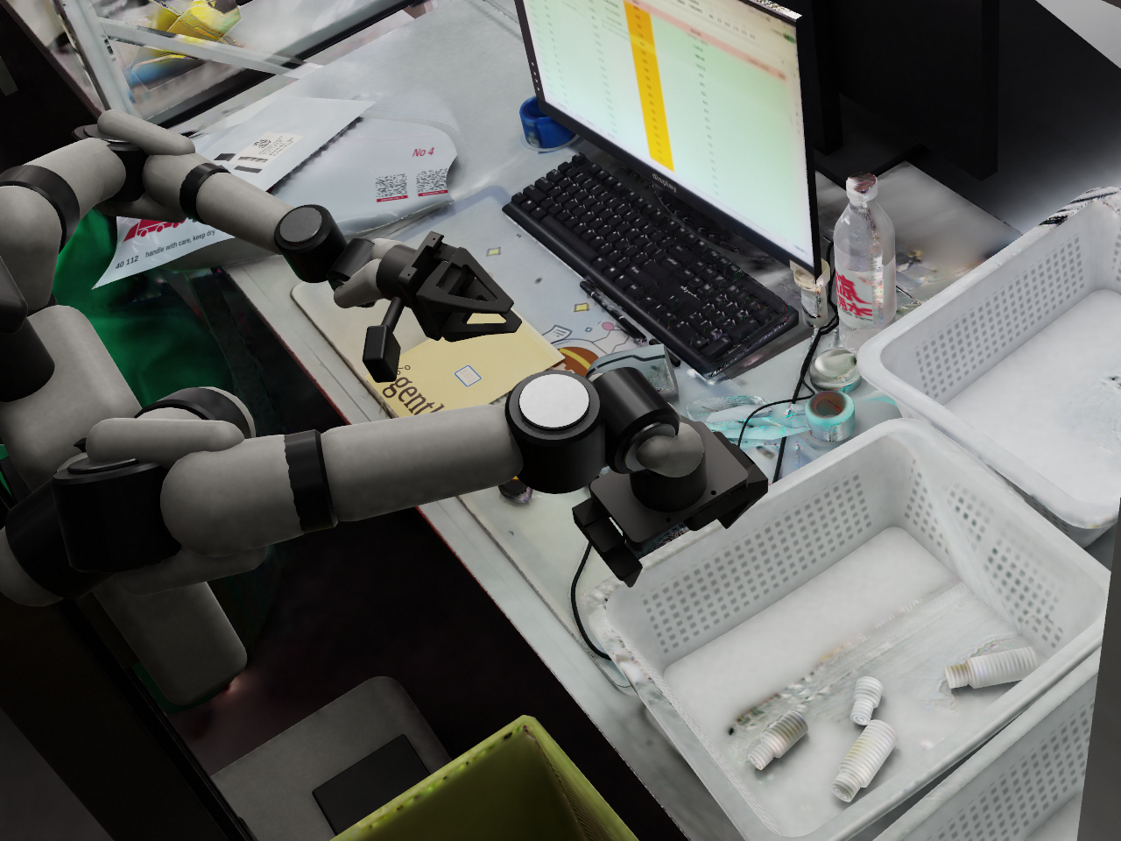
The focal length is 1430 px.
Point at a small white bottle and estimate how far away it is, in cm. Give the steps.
Location: (760, 758)
Edge pixels: (753, 763), (803, 716)
Apparent span = √((803 - 753)² + (763 - 716)²) = 69 px
Actual span ≈ 6.1 cm
Distance from the camera = focal length × actual span / apparent span = 1430 × 6.1 / 69 = 126.4 cm
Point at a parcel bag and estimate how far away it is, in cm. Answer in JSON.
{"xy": [261, 148], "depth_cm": 196.4}
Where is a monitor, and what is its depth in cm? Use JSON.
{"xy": [666, 79], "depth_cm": 160.7}
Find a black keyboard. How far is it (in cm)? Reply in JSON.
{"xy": [588, 227], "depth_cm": 181.7}
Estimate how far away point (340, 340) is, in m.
1.78
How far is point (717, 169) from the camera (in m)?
1.62
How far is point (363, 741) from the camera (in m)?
2.02
